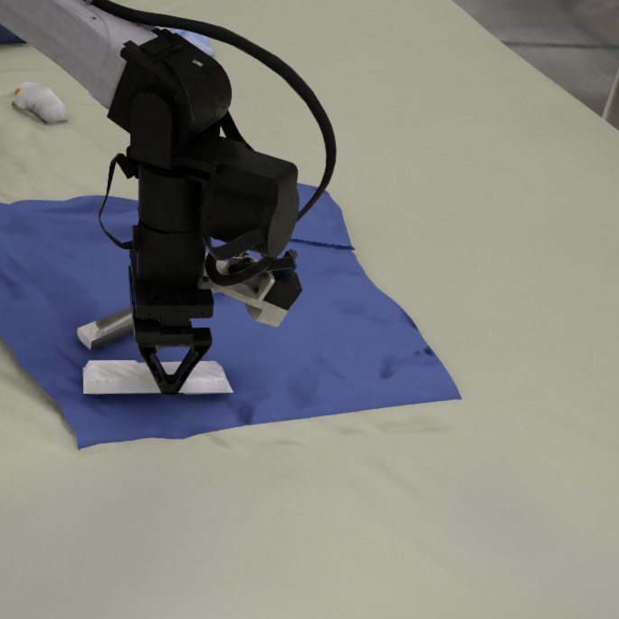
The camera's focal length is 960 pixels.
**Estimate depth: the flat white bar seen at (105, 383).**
86.3 cm

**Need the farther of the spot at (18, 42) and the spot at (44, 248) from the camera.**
The spot at (18, 42)

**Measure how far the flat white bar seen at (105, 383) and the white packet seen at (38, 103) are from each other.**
63.2 cm

